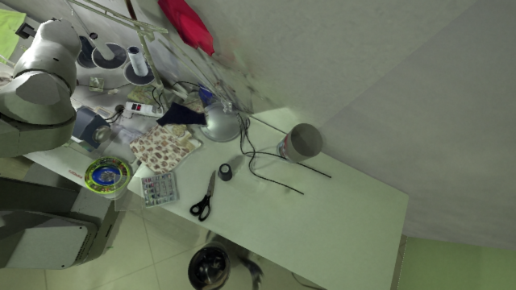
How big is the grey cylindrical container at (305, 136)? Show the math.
True span ~ 19.4 cm
Opposite edges: (285, 161), (317, 129)
Apparent span = sqrt((317 - 285)**2 + (161 - 129)**2) = 45 px
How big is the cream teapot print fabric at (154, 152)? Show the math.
True span ~ 16.6 cm
Opposite edges: (143, 164), (173, 134)
Apparent span = sqrt((173 - 143)**2 + (164 - 134)**2) = 42 px
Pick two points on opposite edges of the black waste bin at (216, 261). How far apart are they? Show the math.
True span ~ 23.9 cm
Opposite edges: (188, 265), (230, 265)
Apparent span = 230 - 188 = 42 px
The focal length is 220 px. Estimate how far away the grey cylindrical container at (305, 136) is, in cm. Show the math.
Distance from the camera = focal length * true span / apparent span = 220 * 19.4 / 45 = 94.8 cm
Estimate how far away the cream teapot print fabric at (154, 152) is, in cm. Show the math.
Distance from the camera = focal length * true span / apparent span = 220 * 16.6 / 42 = 87.0 cm
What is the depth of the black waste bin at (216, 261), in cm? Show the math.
Distance from the camera = focal length * true span / apparent span = 220 * 23.9 / 42 = 125.2 cm
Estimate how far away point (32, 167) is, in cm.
128.2
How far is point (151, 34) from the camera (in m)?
0.575
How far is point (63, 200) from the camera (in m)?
1.176
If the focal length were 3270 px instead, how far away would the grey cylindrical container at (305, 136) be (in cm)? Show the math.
Distance from the camera = focal length * true span / apparent span = 3270 * 19.4 / 45 = 1409.7 cm
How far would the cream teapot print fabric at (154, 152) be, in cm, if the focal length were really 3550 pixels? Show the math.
Distance from the camera = focal length * true span / apparent span = 3550 * 16.6 / 42 = 1403.1 cm
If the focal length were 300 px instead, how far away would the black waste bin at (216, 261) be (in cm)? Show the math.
Distance from the camera = focal length * true span / apparent span = 300 * 23.9 / 42 = 170.7 cm
